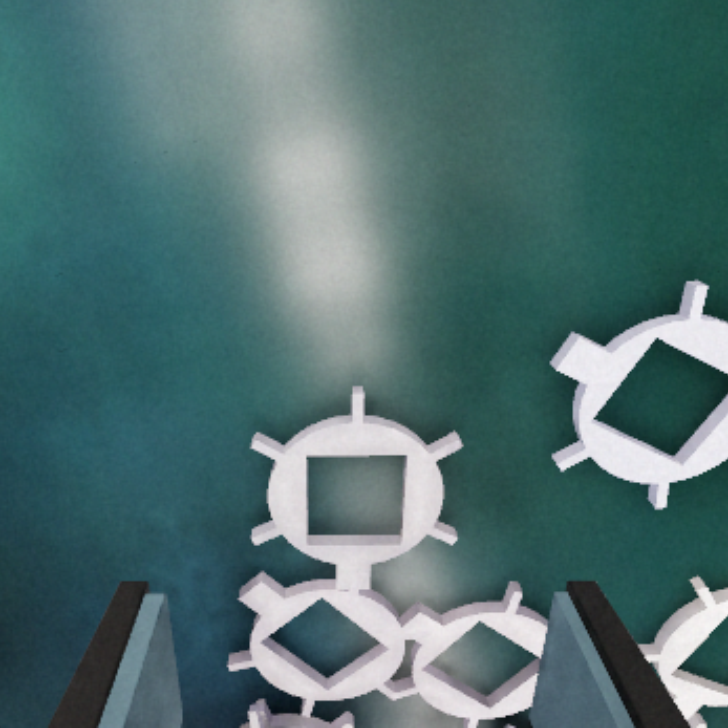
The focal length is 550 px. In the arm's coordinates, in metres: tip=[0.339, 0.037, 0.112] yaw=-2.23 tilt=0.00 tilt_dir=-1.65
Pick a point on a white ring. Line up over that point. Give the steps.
White ring: pixel (340, 433)
Going straight down, the gripper lands at: (345, 499)
Error right in the picture ≈ -0.002 m
Error up in the picture ≈ 0.020 m
Picture right, in the arm's axes = (cos(yaw), sin(yaw)) = (cos(-2.23), sin(-2.23)) = (-0.612, -0.790)
Picture up, in the arm's axes = (-sin(yaw), cos(yaw)) = (0.790, -0.612)
Move = error right · picture right + error up · picture up = -0.002 · (-0.612, -0.790) + 0.020 · (0.790, -0.612) = (0.017, -0.011) m
Target = tip + move = (0.339, 0.037) + (0.017, -0.011) = (0.356, 0.026) m
Length of the move = √(0.017² + (-0.011)²) = 0.02025 m
Lined up before the move (within 0.02 m)? 0.02025 ≥ 0.02, so no
